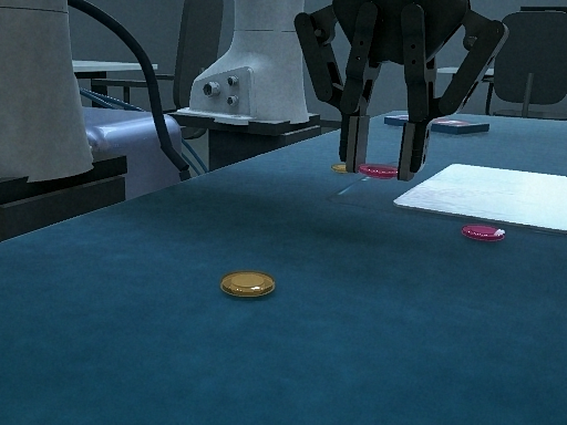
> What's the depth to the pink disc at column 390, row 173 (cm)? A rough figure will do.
38 cm
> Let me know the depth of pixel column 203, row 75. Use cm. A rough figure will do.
96 cm
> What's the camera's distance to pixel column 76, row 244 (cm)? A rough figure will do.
38 cm
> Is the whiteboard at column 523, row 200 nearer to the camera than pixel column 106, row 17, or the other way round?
the whiteboard at column 523, row 200
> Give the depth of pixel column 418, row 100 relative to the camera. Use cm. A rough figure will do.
36 cm
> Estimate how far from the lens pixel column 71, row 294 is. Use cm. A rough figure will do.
31 cm
